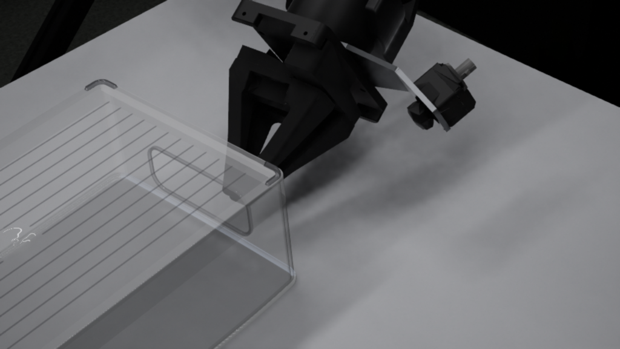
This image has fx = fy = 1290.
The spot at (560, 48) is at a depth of 194.9 centimetres.
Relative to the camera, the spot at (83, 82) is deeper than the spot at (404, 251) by 15.7 centimetres.
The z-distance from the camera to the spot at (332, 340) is 70.1 centimetres.
